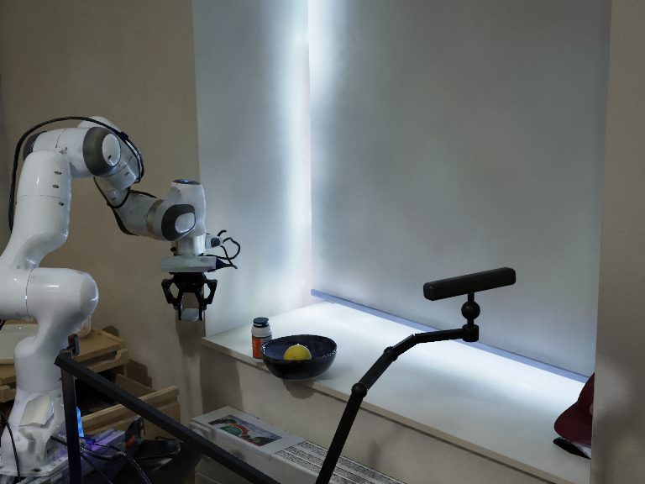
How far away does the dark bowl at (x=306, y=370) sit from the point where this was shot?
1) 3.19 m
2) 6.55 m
1
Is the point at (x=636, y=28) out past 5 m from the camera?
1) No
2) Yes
1
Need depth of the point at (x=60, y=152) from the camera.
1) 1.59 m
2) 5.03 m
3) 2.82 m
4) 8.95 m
3
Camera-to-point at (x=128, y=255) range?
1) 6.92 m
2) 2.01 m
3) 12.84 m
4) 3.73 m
4
